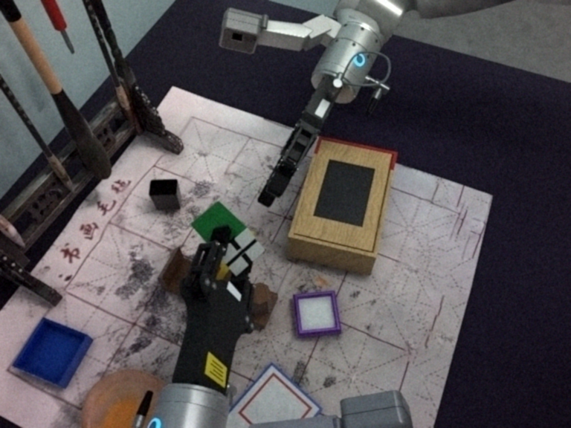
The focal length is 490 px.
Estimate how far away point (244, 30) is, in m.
0.535
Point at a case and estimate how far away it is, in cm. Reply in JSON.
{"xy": [323, 253], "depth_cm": 58.3}
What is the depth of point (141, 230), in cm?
63.8
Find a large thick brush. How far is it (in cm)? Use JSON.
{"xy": [77, 131], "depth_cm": 53.5}
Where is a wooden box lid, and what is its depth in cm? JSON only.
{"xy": [352, 172], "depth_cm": 61.7}
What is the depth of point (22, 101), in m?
0.656
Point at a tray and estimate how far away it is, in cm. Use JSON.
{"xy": [42, 357], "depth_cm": 54.6}
